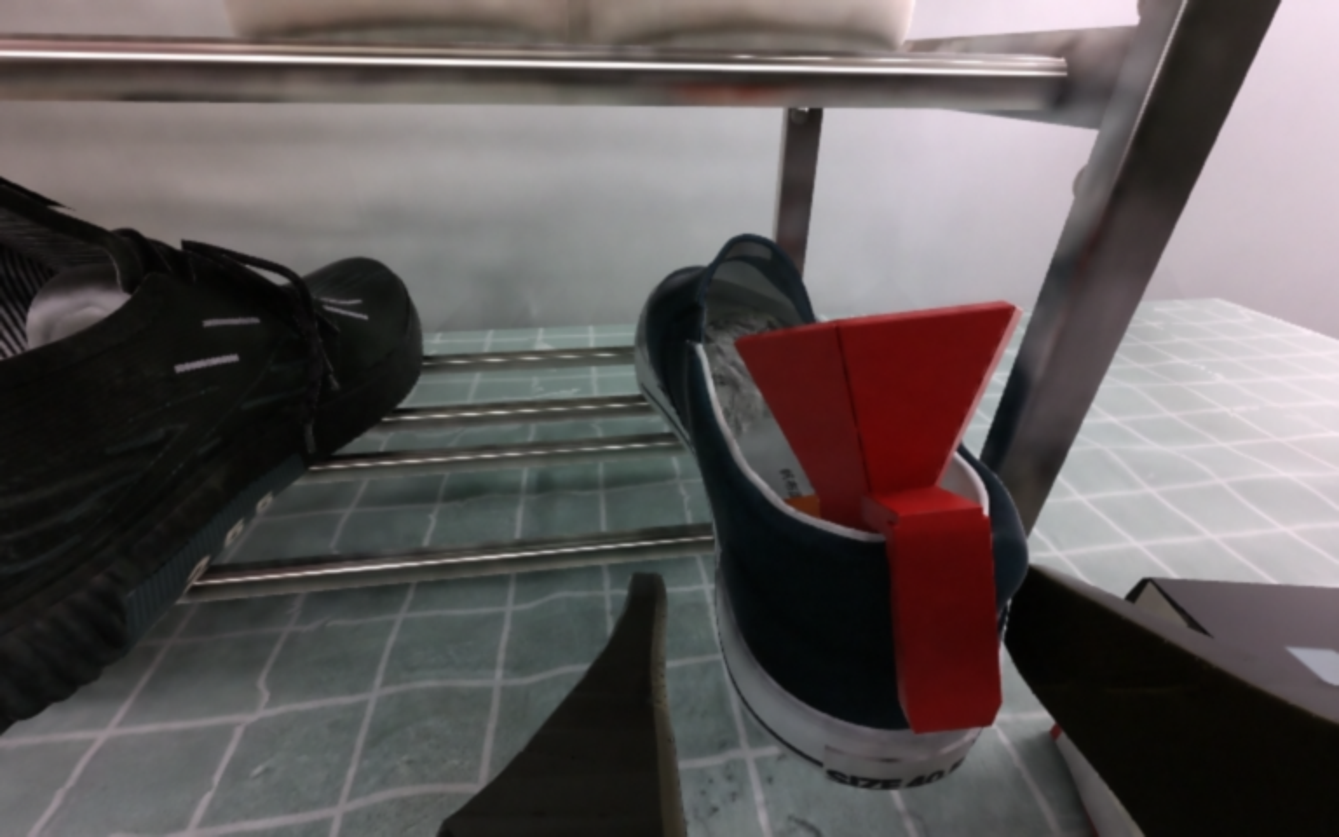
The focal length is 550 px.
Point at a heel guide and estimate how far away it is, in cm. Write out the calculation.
Pixel: (876, 401)
Opposite edges: (877, 315), (924, 733)
Apparent span = sqrt((924 - 877)^2 + (733 - 315)^2) = 421 px
Real span: about 7.0 cm
Depth = focal length * real span / apparent span = 550 * 7.0 / 421 = 9.1 cm
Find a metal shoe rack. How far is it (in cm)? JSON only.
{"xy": [1087, 297], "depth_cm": 12.8}
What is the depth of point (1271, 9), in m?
0.10
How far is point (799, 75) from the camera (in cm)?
12.2
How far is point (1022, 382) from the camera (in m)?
0.14
